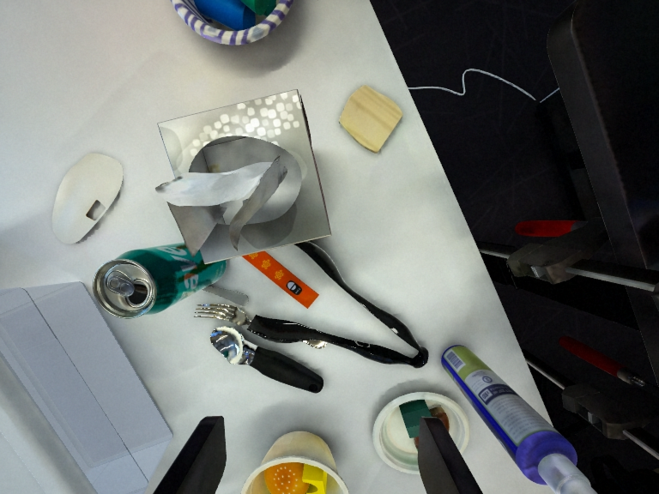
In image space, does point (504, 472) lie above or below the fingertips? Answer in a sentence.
Point (504, 472) appears below the fingertips in the picture.

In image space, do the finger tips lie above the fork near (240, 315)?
No.

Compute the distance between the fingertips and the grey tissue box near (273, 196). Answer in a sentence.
From the fingertips, the distance to the grey tissue box near (273, 196) comes to 0.184 metres.

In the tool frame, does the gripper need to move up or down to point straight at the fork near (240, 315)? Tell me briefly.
Shift down.

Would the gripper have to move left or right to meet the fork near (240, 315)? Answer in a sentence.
In this image, the fork near (240, 315) sits on the gripper's left.

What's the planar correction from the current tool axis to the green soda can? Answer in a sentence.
The planar move that aligns the end effector with the green soda can is 0.156 metres left and 0.036 metres up.

